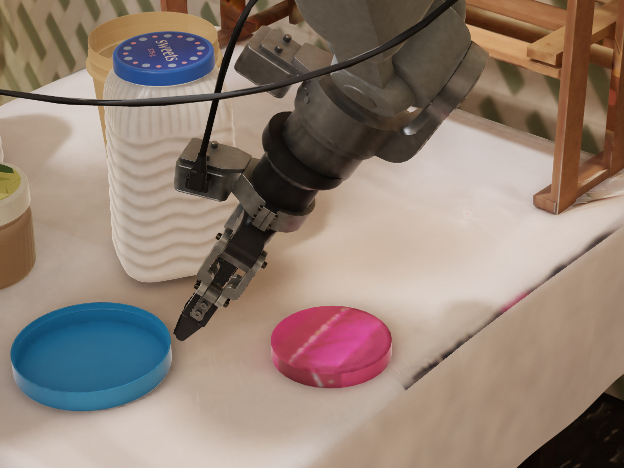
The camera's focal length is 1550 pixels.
[request] Which is closer to the camera if you compare the point at <415, 86> and the point at <129, 125>?
[reply] the point at <415, 86>
[request] What distance is there between the blue jar lid at <151, 59> and the point at <576, 96> in feet?
[reply] approx. 1.3 ft
[request] Depth reading at the blue container lid at <135, 353> in feet?
[reply] approx. 4.2 ft
[request] Depth estimate for the point at <394, 138>, please. Give it in feet.
[reply] approx. 3.6 ft
